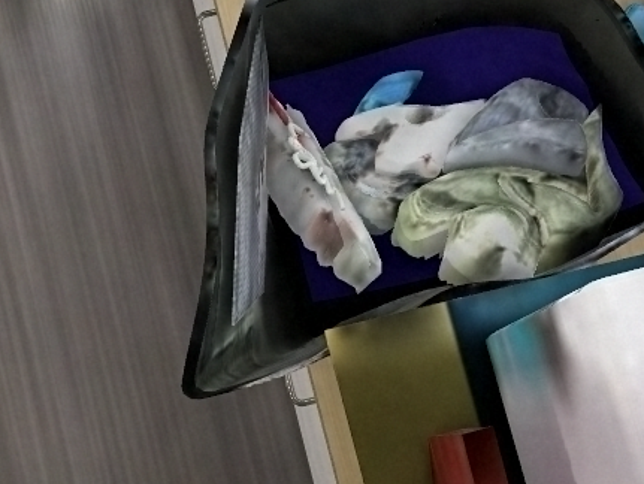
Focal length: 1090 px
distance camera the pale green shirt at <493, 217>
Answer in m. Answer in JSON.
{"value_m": 0.85}
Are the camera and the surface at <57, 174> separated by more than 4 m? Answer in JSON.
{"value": false}
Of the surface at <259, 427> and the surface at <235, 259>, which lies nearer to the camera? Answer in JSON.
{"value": "surface at <235, 259>"}
